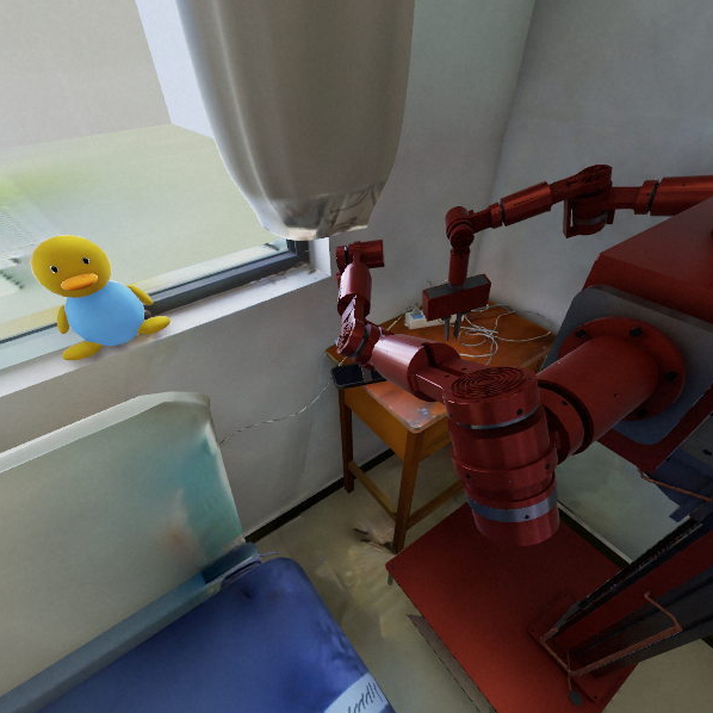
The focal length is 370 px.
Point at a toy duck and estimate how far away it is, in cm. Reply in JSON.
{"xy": [115, 320], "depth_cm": 72.8}
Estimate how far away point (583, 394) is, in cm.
32.2
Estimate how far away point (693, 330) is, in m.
0.330
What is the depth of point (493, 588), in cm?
107.3
